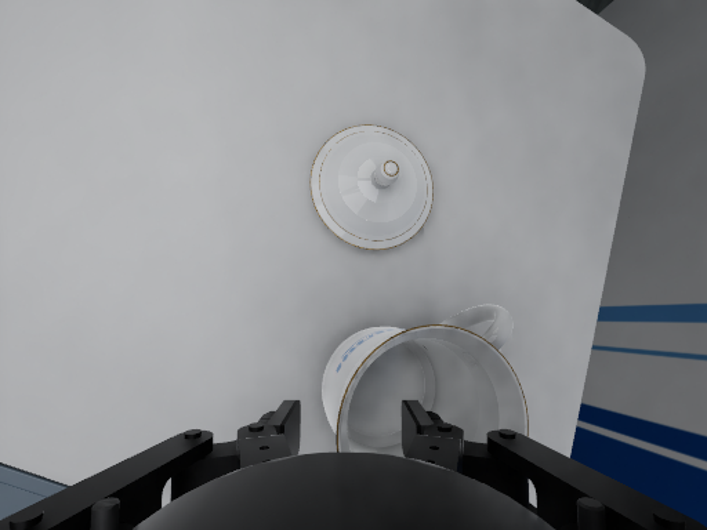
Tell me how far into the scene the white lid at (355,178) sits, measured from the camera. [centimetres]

The depth is 25.4 centimetres.

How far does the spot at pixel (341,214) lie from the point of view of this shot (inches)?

Maybe 10.1 inches.

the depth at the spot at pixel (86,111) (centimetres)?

Roughly 23.9 centimetres from the viewpoint.

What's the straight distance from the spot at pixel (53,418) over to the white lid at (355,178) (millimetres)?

The distance is about 229 millimetres.

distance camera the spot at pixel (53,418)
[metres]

It's about 0.220 metres away.

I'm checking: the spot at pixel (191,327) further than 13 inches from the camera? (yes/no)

no

